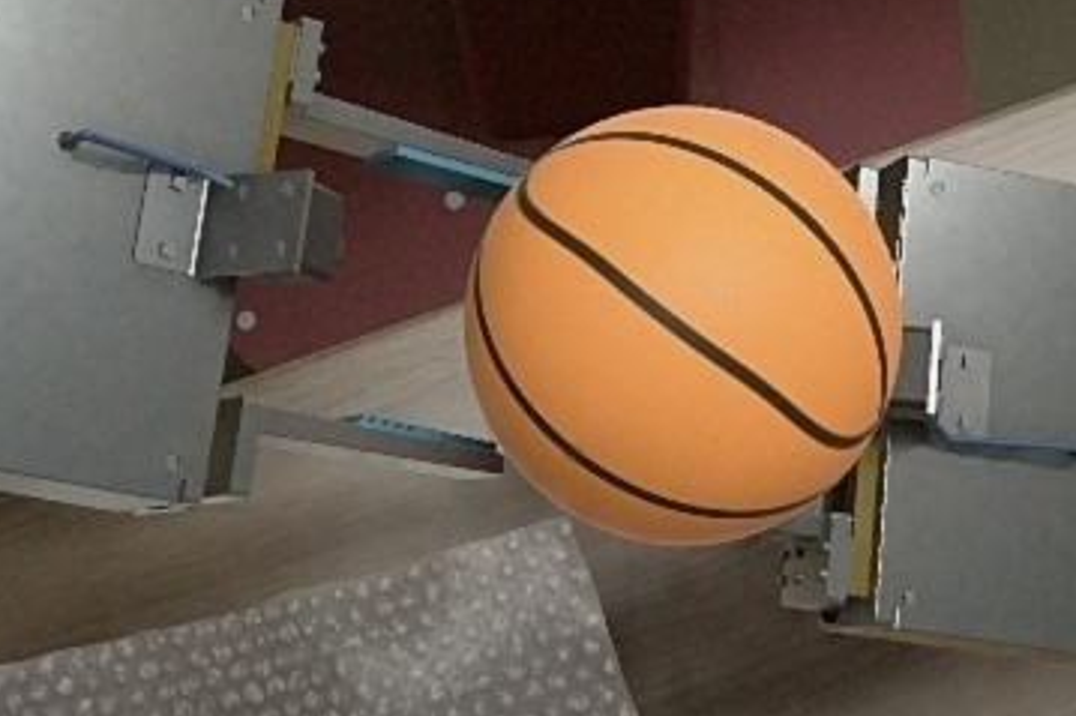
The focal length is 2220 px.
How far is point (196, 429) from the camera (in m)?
0.57
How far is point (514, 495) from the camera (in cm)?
86.6
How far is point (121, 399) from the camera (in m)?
0.57
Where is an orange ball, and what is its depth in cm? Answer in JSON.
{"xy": [642, 375], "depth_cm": 55.8}
